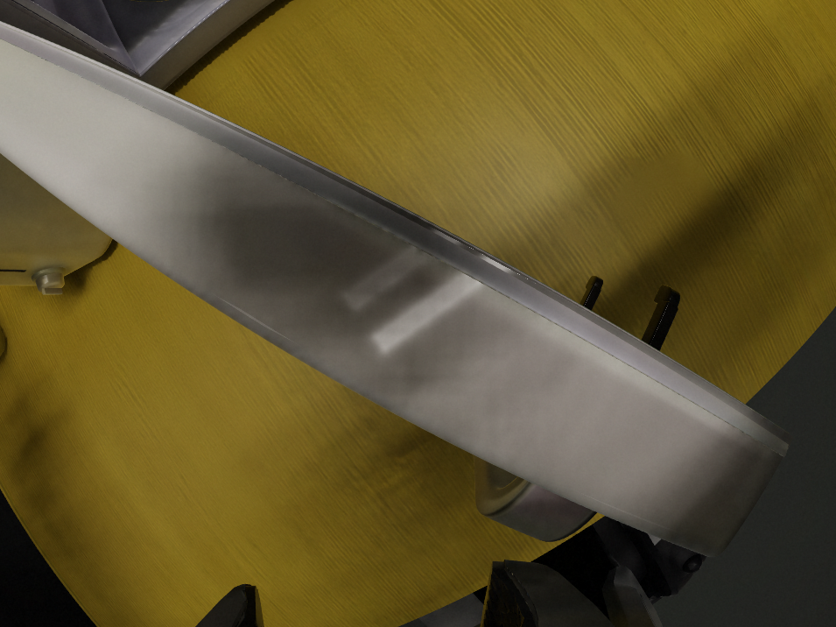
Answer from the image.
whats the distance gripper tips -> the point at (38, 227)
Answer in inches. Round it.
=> 12
